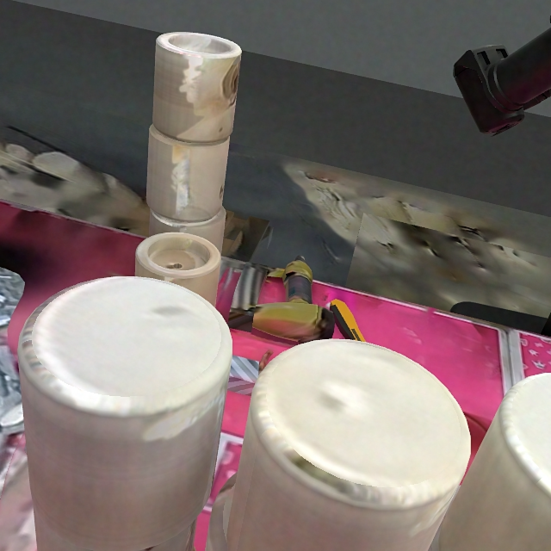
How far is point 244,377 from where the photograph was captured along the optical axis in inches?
35.22

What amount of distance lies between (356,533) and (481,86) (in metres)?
0.891

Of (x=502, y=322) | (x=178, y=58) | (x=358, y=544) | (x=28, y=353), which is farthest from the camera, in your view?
(x=502, y=322)

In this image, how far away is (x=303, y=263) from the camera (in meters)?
1.138

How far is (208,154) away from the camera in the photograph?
3.156ft

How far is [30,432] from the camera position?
1.220 feet

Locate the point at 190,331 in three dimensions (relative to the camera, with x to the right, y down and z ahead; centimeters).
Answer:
(-5.2, 3.4, 38.9)

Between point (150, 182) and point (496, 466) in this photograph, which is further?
point (150, 182)

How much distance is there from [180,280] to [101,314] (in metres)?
0.506

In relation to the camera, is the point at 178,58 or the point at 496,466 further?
the point at 178,58

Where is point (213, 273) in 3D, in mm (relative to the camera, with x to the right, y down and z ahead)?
(-90, -3, 926)

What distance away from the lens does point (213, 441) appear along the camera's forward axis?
401mm

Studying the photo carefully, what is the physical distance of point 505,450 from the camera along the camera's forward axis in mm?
357

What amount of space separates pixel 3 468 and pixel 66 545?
0.354 meters

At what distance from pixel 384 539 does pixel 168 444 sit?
0.126m

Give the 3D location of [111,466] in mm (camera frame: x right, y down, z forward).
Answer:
(-91, 106, 354)

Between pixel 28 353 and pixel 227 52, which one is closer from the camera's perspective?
pixel 28 353

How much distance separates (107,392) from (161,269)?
573mm

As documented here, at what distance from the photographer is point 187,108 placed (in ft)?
3.028

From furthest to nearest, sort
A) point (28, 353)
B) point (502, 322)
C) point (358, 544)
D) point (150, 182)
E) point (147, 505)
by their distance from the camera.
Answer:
1. point (502, 322)
2. point (150, 182)
3. point (147, 505)
4. point (28, 353)
5. point (358, 544)

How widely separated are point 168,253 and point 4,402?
1.032 ft

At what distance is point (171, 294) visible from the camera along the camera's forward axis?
0.417 metres

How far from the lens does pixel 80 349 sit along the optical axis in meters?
0.360
